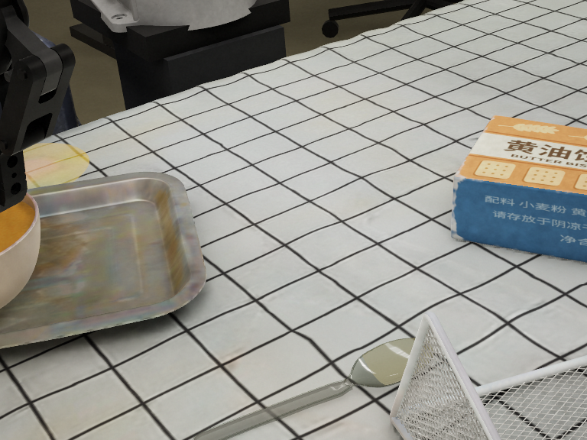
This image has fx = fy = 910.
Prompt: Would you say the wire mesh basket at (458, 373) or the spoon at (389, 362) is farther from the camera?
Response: The spoon

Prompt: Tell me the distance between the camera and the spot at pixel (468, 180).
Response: 55.6 cm

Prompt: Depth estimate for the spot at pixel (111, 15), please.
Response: 95.8 cm

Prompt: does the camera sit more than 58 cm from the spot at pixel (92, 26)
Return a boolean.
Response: True

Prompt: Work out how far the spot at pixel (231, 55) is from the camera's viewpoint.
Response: 95.1 cm

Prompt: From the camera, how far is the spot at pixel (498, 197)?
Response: 55.2 cm

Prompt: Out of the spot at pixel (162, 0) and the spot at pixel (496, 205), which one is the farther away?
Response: The spot at pixel (162, 0)

